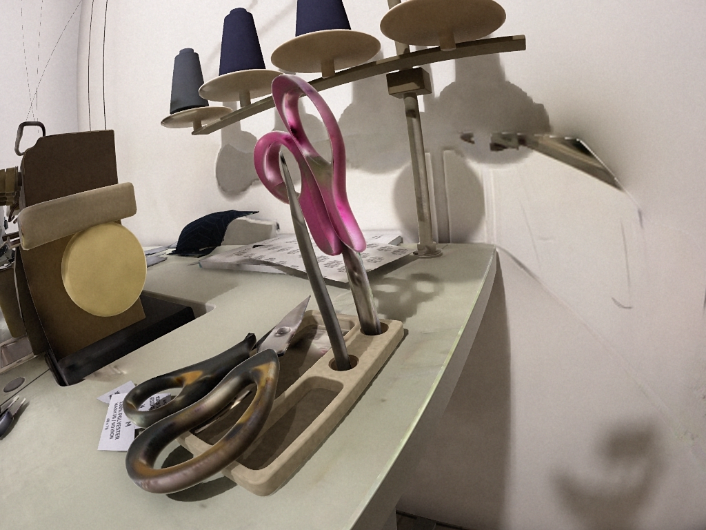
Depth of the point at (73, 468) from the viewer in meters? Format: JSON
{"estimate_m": 0.103}
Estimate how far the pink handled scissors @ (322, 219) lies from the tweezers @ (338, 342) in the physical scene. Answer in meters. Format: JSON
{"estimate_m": 0.072}
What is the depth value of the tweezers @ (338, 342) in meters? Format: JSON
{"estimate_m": 0.172}
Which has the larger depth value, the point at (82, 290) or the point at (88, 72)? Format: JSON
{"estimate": "point at (88, 72)"}
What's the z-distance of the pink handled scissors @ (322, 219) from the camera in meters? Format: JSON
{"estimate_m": 0.193}
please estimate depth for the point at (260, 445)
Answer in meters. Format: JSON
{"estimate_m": 0.131}
